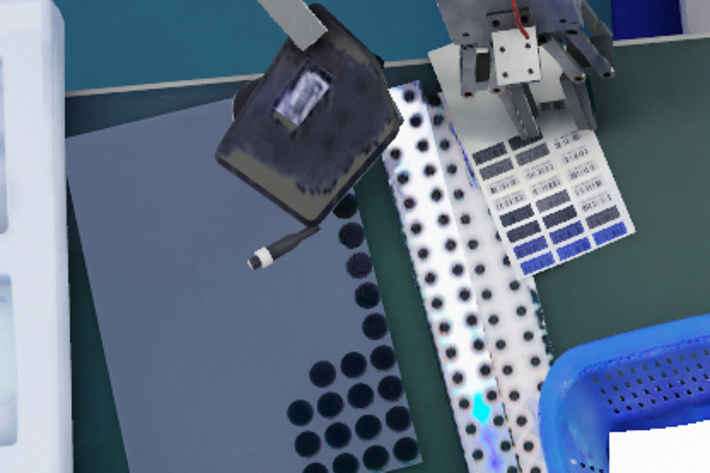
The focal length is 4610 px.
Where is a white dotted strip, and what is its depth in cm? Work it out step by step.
Pixel: (488, 439)
Edge pixels: (425, 319), (475, 306)
Size in pixels = sqrt((475 - 425)^2 + (319 - 306)^2) = 52 px
True size: about 3.4 cm
Depth = focal length * true size / size in pixels = 4610 * 3.4 / 52 = 301.4 cm
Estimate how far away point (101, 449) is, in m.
2.993
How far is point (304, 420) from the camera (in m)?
2.973
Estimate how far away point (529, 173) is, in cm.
298.0
